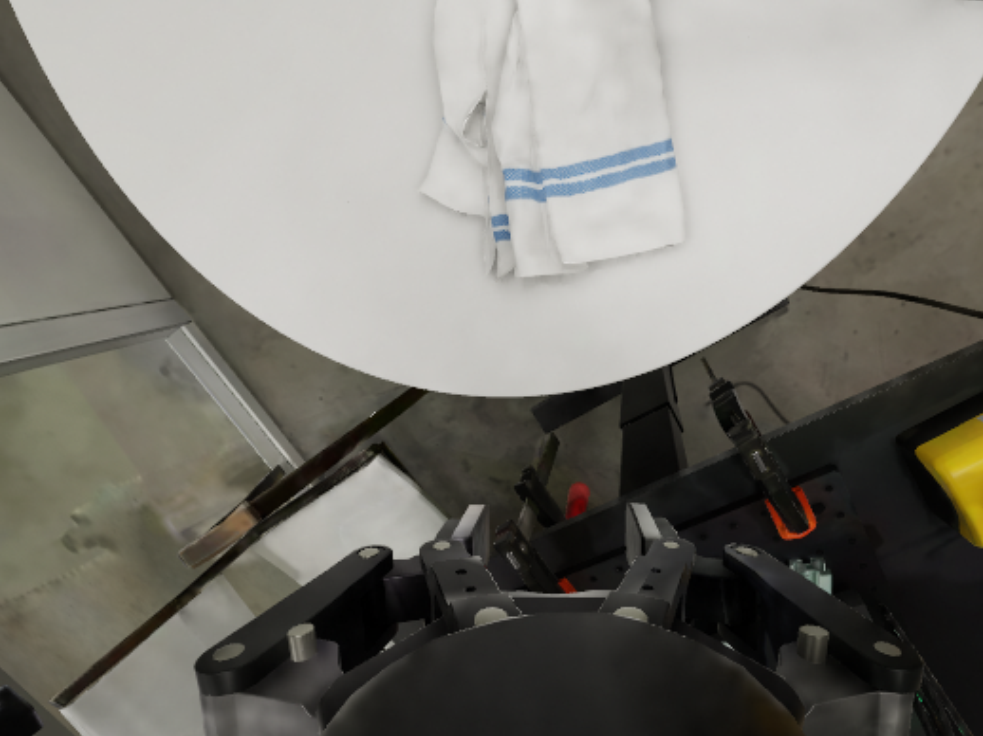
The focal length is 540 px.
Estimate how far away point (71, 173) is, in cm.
128.3
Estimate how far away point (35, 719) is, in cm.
40.2
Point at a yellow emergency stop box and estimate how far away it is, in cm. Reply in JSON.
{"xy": [964, 458], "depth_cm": 34.5}
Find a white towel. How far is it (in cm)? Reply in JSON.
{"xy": [505, 150], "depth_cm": 46.1}
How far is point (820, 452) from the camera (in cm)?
41.2
